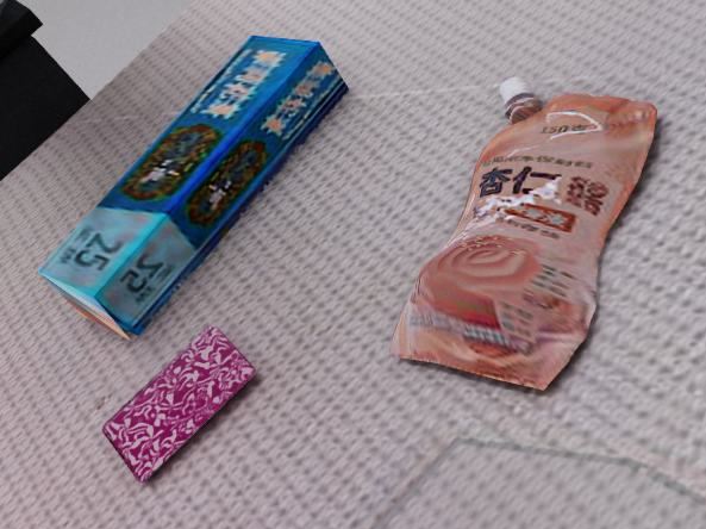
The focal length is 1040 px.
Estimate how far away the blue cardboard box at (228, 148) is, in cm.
65.9
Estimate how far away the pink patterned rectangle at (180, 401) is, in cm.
58.0
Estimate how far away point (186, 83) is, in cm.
79.1
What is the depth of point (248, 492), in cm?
54.9
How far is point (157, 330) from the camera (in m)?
0.646
